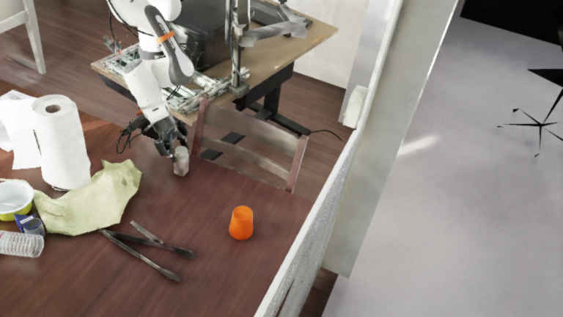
In real life, the orange cup seen at 244,228 is about 0.11m long.
The depth of the blue-grey container is 1.36m.
For the spice jar seen at 182,169 versus the dark utensil, the deeper object is the spice jar.
The distance between the lens and the yellow-green cloth seen at 76,205 is 1.45m.
